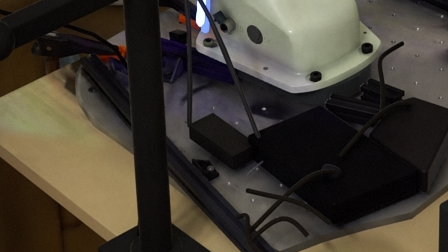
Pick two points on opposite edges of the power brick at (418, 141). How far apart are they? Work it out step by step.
Real size ≈ 8.2 cm
Opposite edges: (378, 122), (445, 154)
Size in pixels = √((445 − 378)² + (154 − 122)²) = 74 px
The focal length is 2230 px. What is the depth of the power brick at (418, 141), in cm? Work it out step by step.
Distance from the camera = focal length × real size ÷ size in pixels = 2230 × 8.2 ÷ 74 = 247.1 cm
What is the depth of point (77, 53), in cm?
260.7
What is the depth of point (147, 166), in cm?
223.5
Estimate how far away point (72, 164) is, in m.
2.478
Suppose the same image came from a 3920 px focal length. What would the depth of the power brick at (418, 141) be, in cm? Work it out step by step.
Distance from the camera = focal length × real size ÷ size in pixels = 3920 × 8.2 ÷ 74 = 434.4 cm
